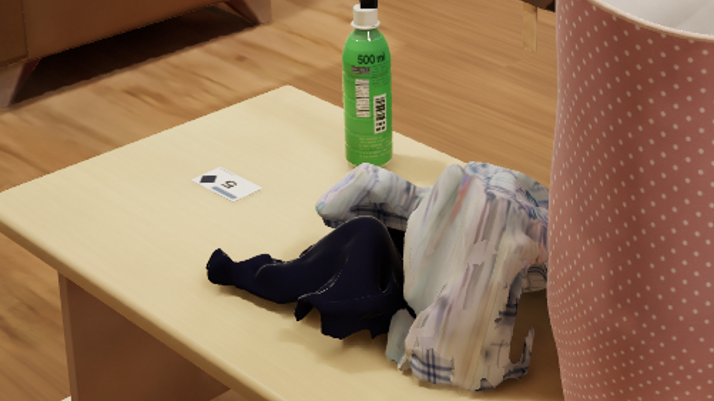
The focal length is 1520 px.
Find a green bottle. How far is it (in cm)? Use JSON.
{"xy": [369, 129], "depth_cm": 192.1}
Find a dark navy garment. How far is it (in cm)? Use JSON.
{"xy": [369, 278], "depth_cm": 155.7}
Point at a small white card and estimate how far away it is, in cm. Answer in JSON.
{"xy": [230, 181], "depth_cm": 191.2}
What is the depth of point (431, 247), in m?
1.547
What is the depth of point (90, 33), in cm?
328.9
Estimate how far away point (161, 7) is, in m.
3.407
